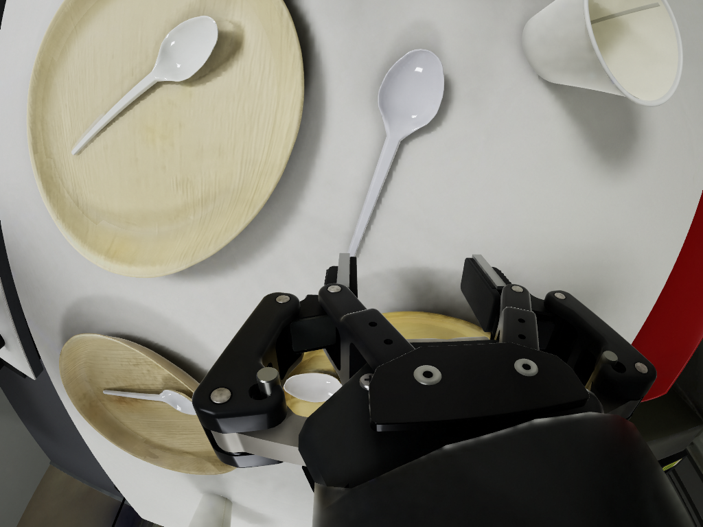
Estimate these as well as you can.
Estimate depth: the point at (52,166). 19.2 centimeters
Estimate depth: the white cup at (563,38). 11.6 centimeters
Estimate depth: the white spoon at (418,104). 18.7 centimeters
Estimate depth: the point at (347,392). 7.8 centimeters
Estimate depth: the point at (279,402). 7.3 centimeters
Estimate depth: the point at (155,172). 20.4 centimeters
